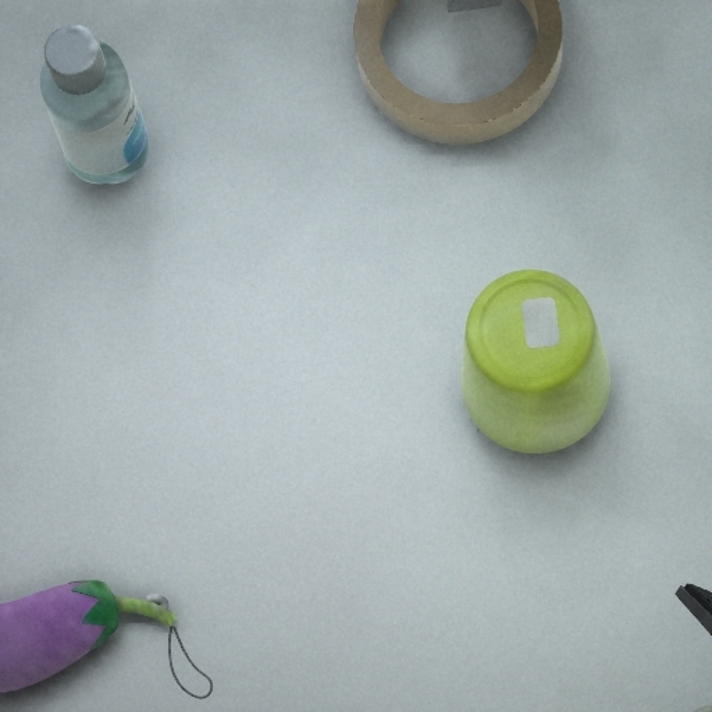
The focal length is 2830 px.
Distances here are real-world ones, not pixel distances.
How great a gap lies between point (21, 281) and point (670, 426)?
0.31 m

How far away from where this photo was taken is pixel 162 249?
4.366 ft

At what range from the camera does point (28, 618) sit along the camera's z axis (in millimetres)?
1257

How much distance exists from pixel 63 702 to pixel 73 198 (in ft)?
0.79

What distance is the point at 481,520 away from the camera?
1.28m

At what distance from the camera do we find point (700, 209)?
1318 mm

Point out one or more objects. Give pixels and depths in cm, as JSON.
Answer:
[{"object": "clear small bottle", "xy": [92, 141], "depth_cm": 128.5}, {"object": "purple plush eggplant keychain", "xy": [47, 620], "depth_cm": 125.5}]

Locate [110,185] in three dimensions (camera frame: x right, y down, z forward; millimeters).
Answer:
(-117, -81, 1342)

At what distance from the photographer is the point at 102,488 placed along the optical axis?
4.265ft

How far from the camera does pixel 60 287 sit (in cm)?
132.9

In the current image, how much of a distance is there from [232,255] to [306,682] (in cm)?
20.6

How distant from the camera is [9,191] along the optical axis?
1.34 meters

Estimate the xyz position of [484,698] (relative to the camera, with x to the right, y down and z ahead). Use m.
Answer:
(0.057, 0.153, 1.260)

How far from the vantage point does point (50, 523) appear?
1297mm

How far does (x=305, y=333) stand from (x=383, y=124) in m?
0.11
